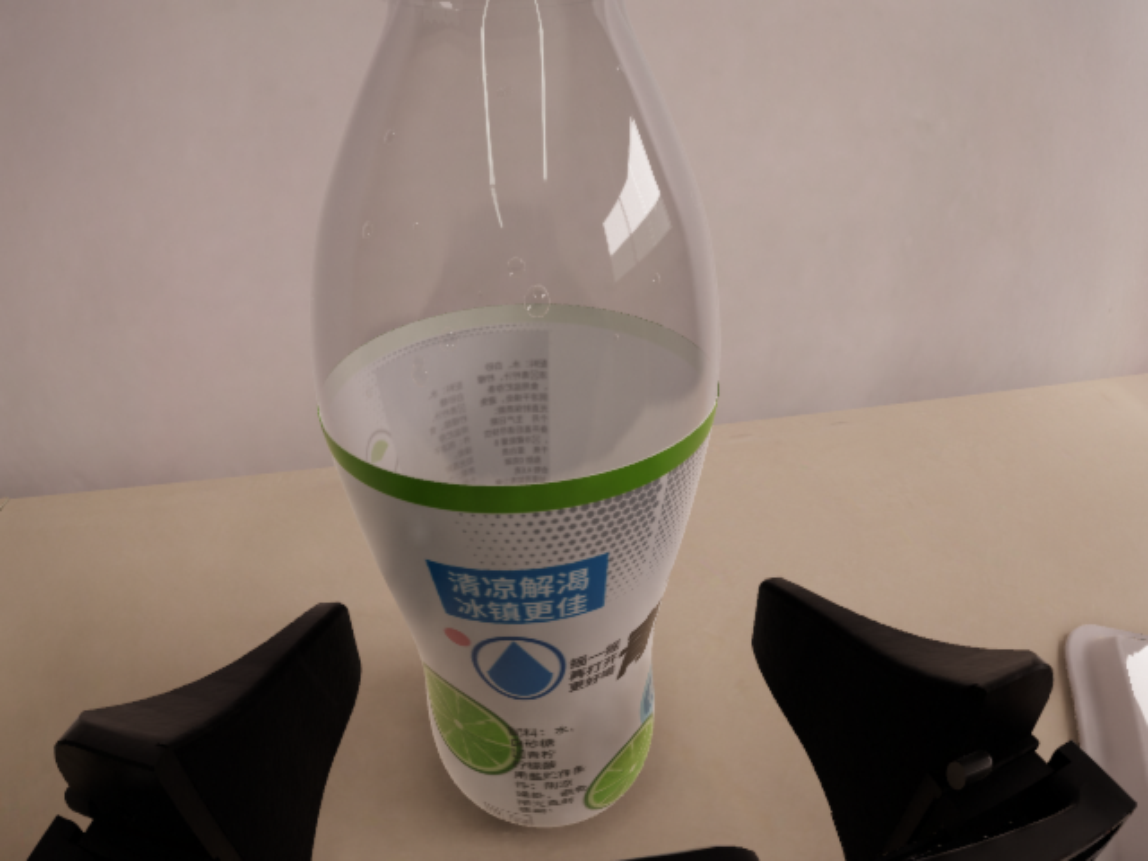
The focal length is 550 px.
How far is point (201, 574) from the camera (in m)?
0.221
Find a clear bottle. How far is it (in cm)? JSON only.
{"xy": [522, 239], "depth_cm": 5.4}
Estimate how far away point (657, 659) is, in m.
0.195
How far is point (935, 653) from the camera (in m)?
0.071
